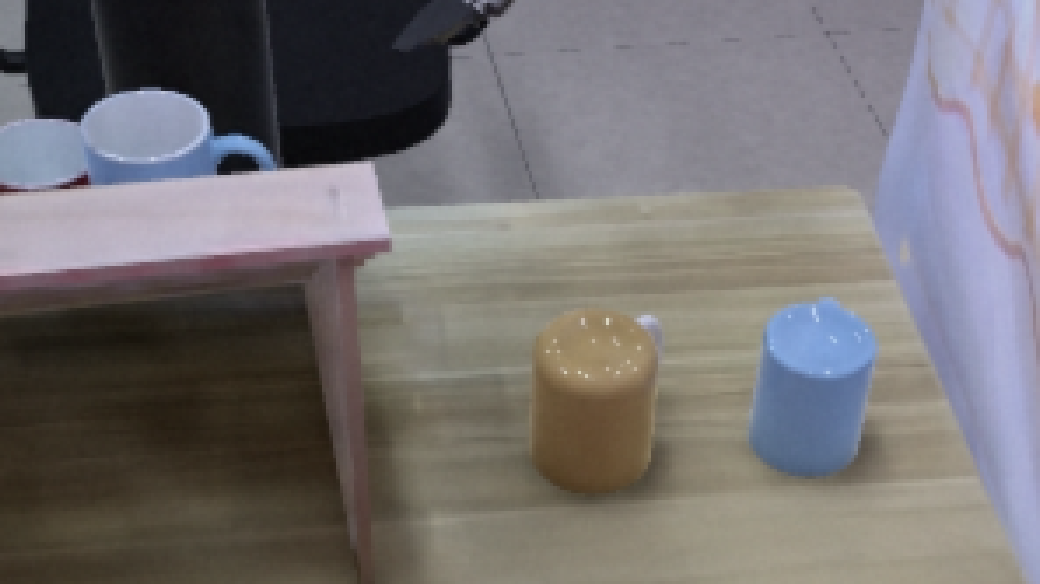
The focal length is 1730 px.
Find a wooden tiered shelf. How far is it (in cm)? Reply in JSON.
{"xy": [113, 239], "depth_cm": 88.0}
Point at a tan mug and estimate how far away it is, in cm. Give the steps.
Position in the image: (600, 400)
Edge pixels: (581, 492), (602, 311)
Span in the image = √((602 − 581)² + (492 − 311)²) = 182 px
True span ≈ 12.3 cm
Distance from the camera = focal length × true span / span in the image = 1730 × 12.3 / 182 = 116.9 cm
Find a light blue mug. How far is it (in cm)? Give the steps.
Position in the image: (810, 361)
Edge pixels: (794, 474), (829, 297)
Span in the image = √((829 − 794)² + (474 − 297)²) = 180 px
True span ≈ 12.8 cm
Distance from the camera = focal length × true span / span in the image = 1730 × 12.8 / 180 = 123.0 cm
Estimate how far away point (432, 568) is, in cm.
112.2
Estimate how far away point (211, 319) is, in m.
1.27
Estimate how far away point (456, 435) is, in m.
1.21
